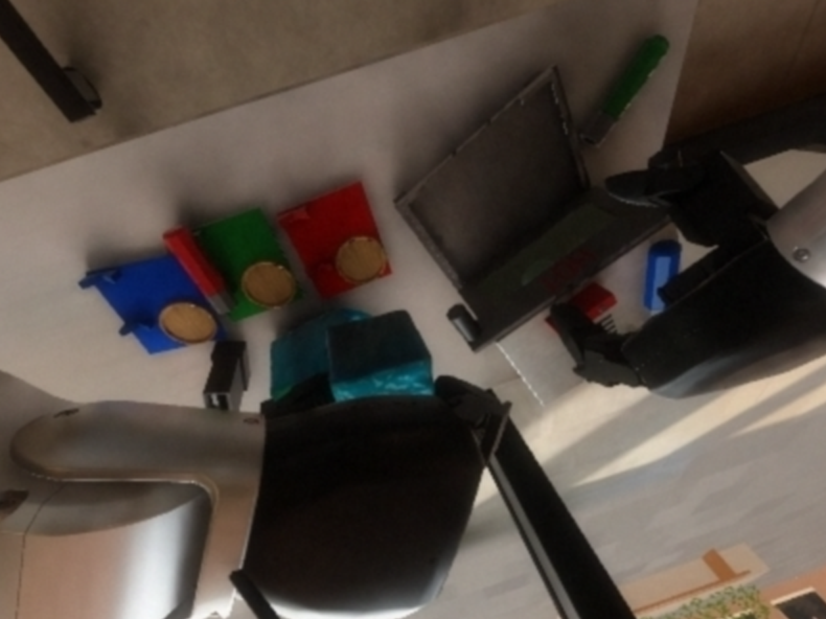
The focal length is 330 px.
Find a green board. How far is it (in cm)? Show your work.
Position in the image: (257, 286)
Edge pixels: (228, 216), (268, 310)
Apparent size = sqrt((268 - 228)**2 + (310 - 216)**2) = 102 px
Actual size ~ 9.0 cm
Distance from the camera = focal length * actual size / apparent size = 330 * 9.0 / 102 = 29.1 cm
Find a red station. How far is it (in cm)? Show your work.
Position in the image: (345, 236)
Edge pixels: (317, 197), (352, 288)
Apparent size = sqrt((352 - 317)**2 + (288 - 197)**2) = 97 px
Actual size ~ 9.1 cm
Distance from the camera = focal length * actual size / apparent size = 330 * 9.1 / 97 = 31.0 cm
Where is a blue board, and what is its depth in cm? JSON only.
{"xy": [160, 296], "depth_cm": 30.1}
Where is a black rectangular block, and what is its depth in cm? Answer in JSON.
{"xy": [227, 388], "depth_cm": 29.7}
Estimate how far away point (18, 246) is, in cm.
26.0
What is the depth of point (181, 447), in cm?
8.4
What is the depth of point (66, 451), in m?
0.074
